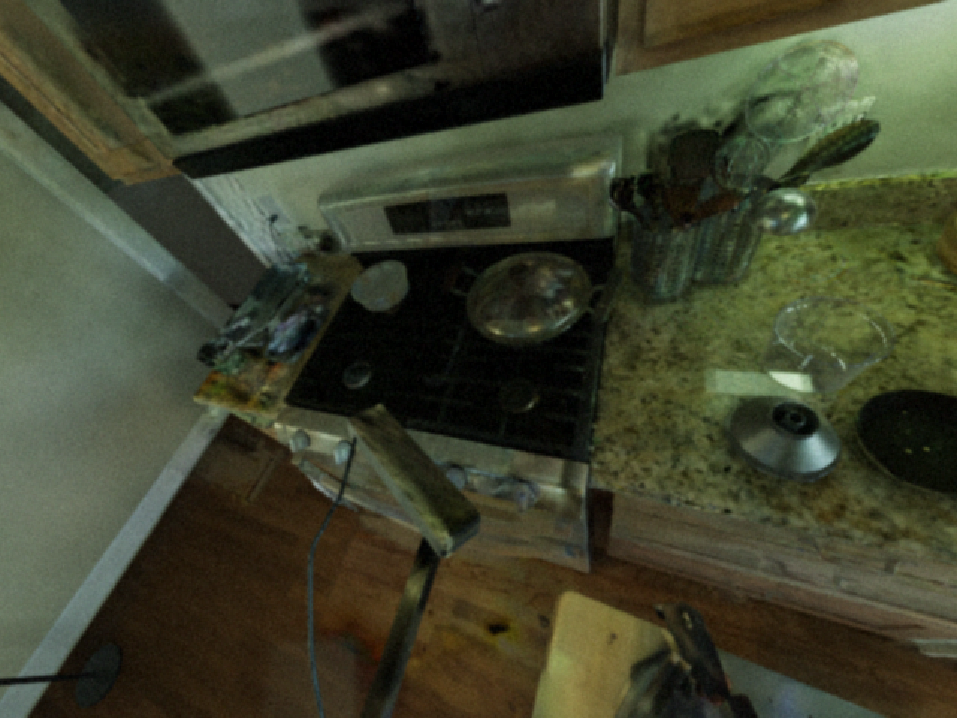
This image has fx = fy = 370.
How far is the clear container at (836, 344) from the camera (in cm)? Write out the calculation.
Actual span: about 15.7 cm
Edge pixels: (813, 394), (844, 299)
Span in pixels = sqrt((844 - 813)^2 + (394 - 299)^2) = 100 px
Depth = focal length * actual span / span in pixels = 370 * 15.7 / 100 = 58.1 cm
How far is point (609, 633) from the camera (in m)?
0.559
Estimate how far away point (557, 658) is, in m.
0.561
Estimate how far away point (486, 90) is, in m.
0.432
